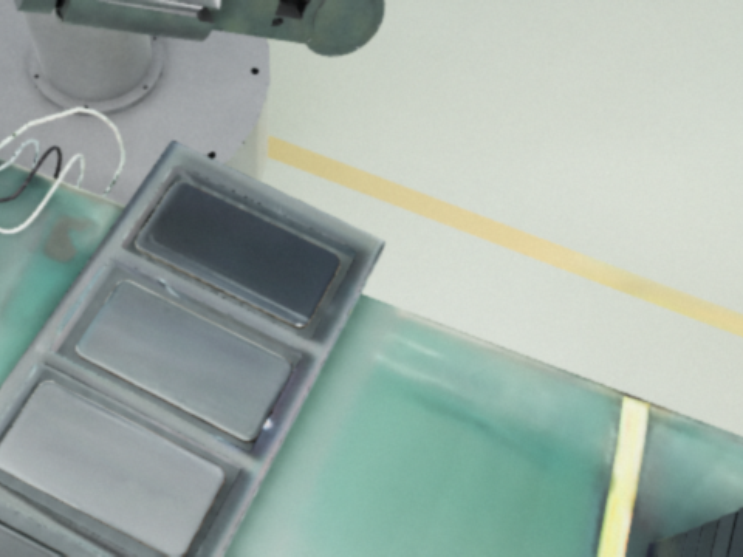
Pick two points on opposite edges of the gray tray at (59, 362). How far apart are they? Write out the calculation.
Real size ~ 20.7 cm
Edges: (38, 332), (259, 486)
Size in pixels = sqrt((259 - 38)**2 + (486 - 332)**2) = 269 px
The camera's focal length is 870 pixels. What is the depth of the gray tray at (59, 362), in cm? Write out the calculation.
Depth = focal length * real size / size in pixels = 870 * 20.7 / 269 = 66.9 cm
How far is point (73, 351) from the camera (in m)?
0.68
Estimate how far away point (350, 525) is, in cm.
65.4
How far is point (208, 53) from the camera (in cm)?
131.0
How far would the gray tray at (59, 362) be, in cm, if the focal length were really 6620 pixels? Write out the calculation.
Depth = focal length * real size / size in pixels = 6620 * 20.7 / 269 = 509.4 cm
